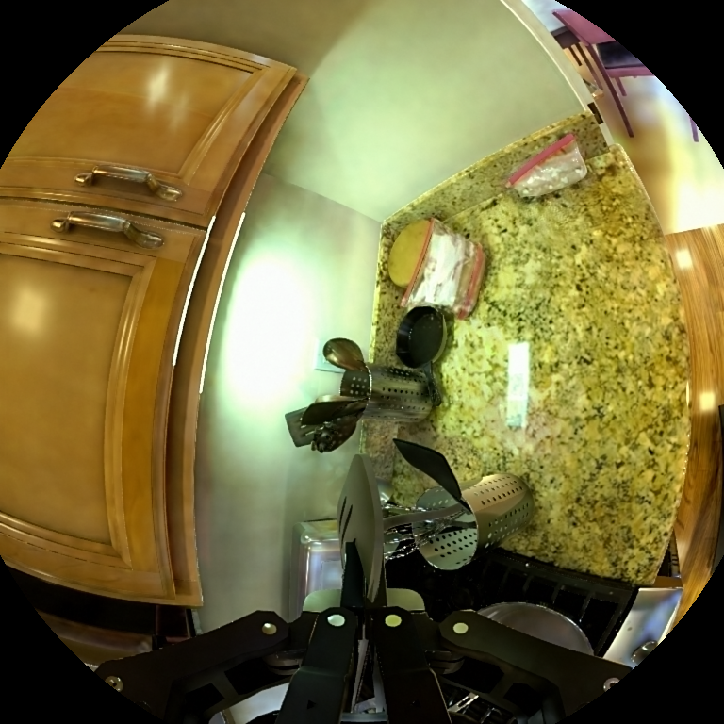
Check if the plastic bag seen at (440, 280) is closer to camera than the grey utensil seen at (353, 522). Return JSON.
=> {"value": false}
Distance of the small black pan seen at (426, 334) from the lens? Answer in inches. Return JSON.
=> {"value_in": 26.5}
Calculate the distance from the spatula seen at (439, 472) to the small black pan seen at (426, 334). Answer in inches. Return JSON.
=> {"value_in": 16.7}
